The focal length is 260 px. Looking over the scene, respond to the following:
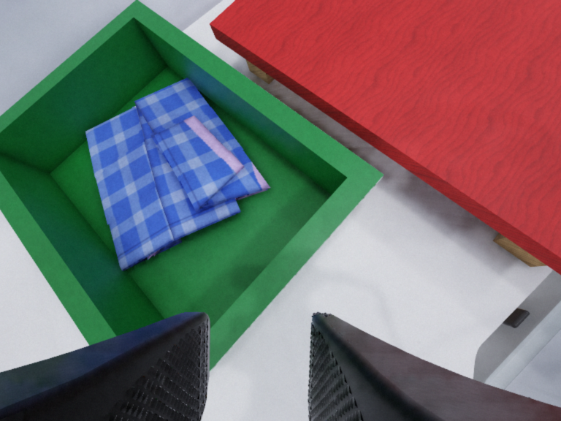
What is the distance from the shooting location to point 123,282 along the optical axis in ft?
0.950

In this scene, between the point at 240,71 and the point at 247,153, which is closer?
the point at 247,153

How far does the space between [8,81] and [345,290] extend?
498 millimetres

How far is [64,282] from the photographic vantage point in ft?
0.788

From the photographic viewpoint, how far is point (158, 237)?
29.7 centimetres

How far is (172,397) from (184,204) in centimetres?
27.2

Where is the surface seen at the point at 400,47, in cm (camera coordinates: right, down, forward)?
(12.2, -16.5, 25.6)

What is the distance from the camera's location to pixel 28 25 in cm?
32.0

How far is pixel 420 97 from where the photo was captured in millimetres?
237

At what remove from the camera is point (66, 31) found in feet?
1.132

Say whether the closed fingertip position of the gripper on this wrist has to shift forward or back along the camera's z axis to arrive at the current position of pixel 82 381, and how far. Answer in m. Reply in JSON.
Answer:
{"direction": "back", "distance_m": 0.041}

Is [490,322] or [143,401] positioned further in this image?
[490,322]

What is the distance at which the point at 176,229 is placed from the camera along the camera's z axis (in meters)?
0.292

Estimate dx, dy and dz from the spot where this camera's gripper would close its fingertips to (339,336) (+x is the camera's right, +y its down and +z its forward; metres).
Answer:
(0.015, -0.015, -0.025)

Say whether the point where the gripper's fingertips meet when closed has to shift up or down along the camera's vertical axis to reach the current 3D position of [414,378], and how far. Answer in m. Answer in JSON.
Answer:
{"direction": "up", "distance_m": 0.018}

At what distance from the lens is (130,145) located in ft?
1.126

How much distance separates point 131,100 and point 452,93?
1.359ft

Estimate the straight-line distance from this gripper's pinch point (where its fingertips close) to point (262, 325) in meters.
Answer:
0.225

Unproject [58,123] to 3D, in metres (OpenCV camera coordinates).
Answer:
(-0.288, -0.113, 0.342)

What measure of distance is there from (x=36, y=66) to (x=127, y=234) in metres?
0.264

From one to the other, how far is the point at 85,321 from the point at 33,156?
256mm

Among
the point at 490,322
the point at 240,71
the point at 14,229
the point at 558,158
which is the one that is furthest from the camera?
the point at 240,71

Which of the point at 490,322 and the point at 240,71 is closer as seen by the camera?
the point at 490,322

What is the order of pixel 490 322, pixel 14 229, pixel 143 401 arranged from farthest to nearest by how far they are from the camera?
pixel 14 229, pixel 490 322, pixel 143 401

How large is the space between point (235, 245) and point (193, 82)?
9.34 inches

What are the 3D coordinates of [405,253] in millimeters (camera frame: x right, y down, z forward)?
(135, 46, 274)

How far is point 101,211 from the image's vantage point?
0.344 m
